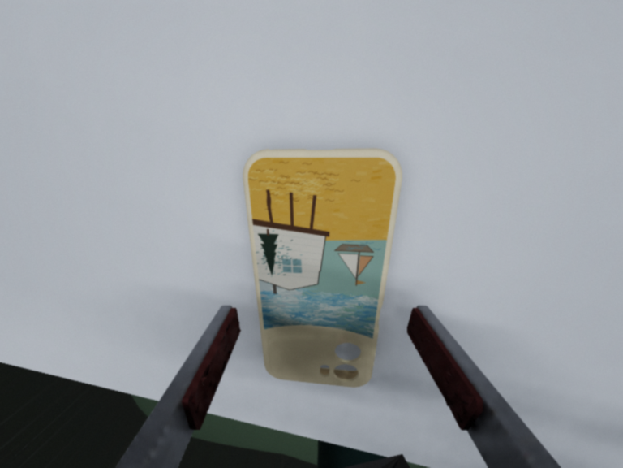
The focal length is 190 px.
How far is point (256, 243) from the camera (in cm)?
10.9
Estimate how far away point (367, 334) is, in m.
0.123
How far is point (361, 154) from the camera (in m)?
0.088
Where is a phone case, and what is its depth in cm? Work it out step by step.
Pixel: (293, 217)
Endpoints: (253, 267), (388, 267)
Apparent size = 388 - 253 = 135 px
True size ≈ 7.9 cm
Distance = focal length · true size / apparent size = 190 · 7.9 / 135 = 11.1 cm
